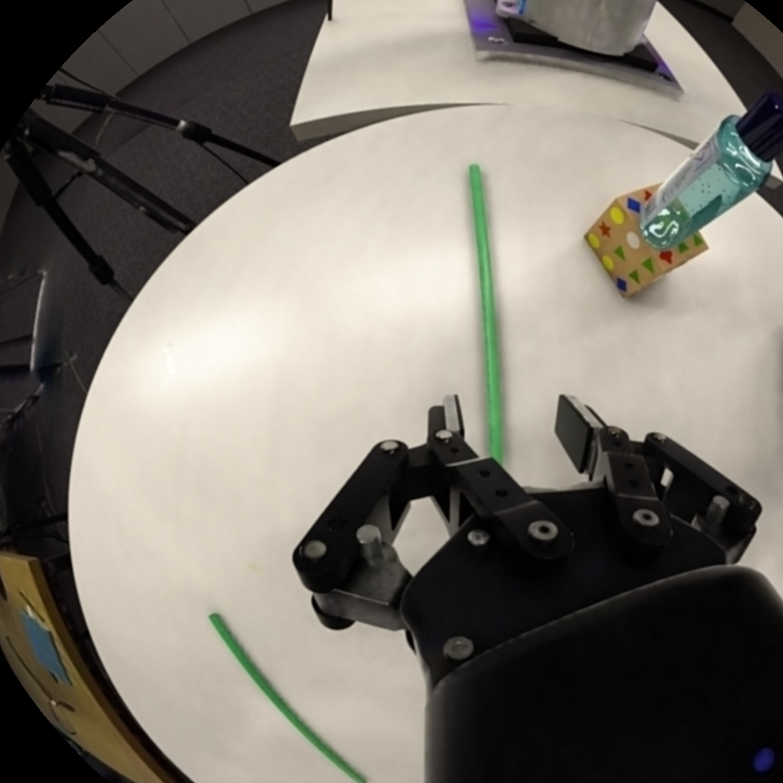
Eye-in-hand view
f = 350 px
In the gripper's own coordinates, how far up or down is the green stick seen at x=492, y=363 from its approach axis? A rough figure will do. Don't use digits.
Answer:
Up one centimetre
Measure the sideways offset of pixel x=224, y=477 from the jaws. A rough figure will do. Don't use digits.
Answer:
Left eighteen centimetres
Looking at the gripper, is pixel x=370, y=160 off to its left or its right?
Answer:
Left
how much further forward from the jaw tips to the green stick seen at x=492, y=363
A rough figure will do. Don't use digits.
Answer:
Five centimetres
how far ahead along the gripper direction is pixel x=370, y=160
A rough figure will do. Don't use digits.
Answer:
Twelve centimetres
